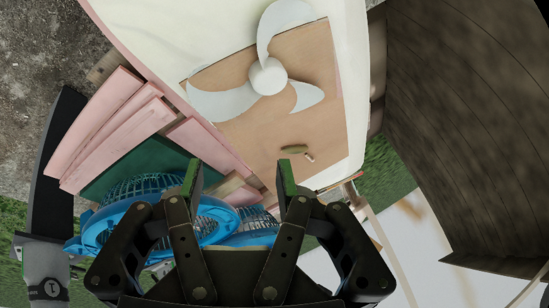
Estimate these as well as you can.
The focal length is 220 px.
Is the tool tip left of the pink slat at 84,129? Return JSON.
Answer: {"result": false}
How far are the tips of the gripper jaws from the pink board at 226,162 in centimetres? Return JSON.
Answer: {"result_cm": 27.4}
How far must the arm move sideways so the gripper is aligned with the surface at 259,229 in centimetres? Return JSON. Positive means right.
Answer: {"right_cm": 2.7}
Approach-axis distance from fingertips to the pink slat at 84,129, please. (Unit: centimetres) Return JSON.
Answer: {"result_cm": 11.9}
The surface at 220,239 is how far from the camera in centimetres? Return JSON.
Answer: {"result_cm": 46.0}
